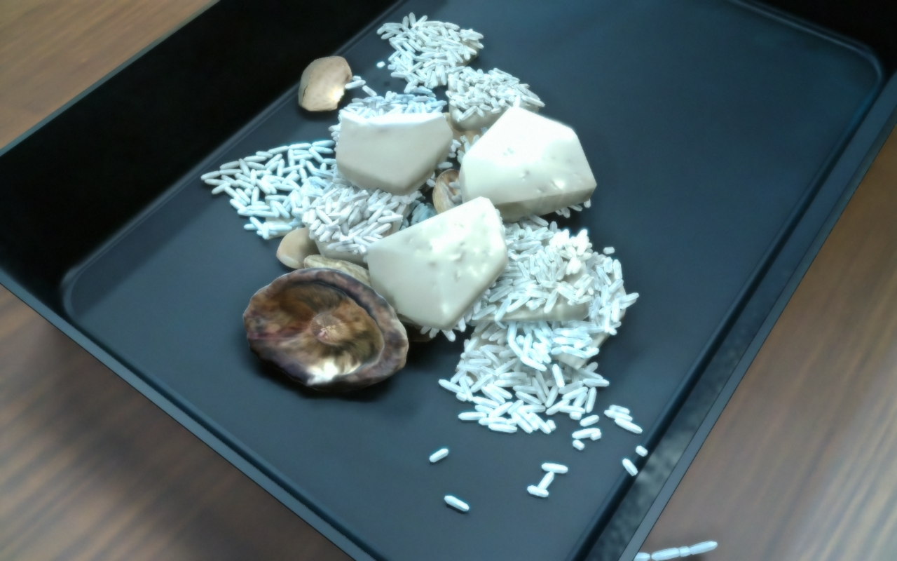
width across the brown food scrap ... 3.1 cm
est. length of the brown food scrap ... 4.5 cm
